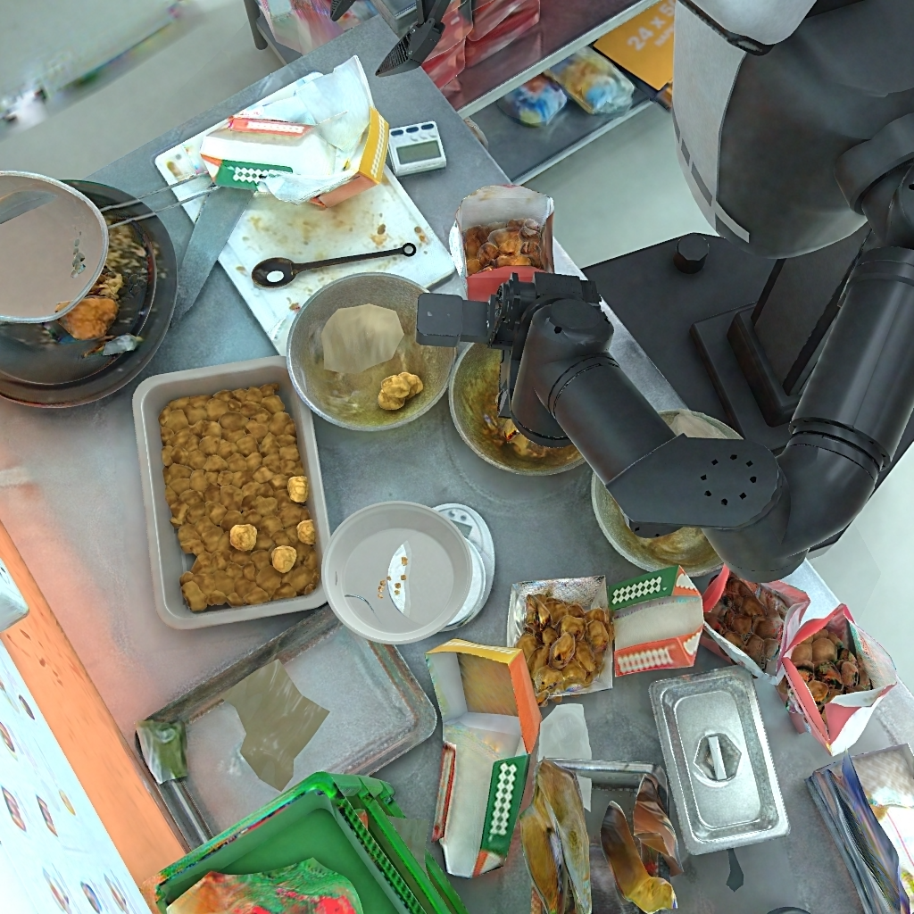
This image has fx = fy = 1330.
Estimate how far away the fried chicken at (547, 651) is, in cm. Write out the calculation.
True size: about 9.8 cm
Edges: (515, 644), (602, 663)
Size in pixels = sqrt((602 - 515)^2 + (663 - 644)^2) = 89 px
Distance from the camera = focal length * true size / size in pixels = 1330 * 9.8 / 89 = 146.4 cm
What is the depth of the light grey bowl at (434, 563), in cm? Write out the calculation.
True size: about 16.8 cm
Edges: (321, 572), (472, 572)
Size in pixels = 472 - 321 = 151 px
Distance from the camera = focal length * true size / size in pixels = 1330 * 16.8 / 151 = 148.0 cm
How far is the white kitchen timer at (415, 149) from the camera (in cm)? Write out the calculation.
True size: about 6.7 cm
Edges: (390, 155), (441, 144)
Size in pixels = sqrt((441 - 390)^2 + (155 - 144)^2) = 52 px
Distance from the camera = focal length * true size / size in pixels = 1330 * 6.7 / 52 = 171.4 cm
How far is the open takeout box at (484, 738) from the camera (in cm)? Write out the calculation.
True size: about 23.6 cm
Edges: (481, 644), (490, 870)
Size in pixels = sqrt((490 - 481)^2 + (870 - 644)^2) = 226 px
Distance from the camera = focal length * true size / size in pixels = 1330 * 23.6 / 226 = 138.9 cm
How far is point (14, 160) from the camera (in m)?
2.668
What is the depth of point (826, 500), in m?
1.029
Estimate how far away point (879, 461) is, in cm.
105.1
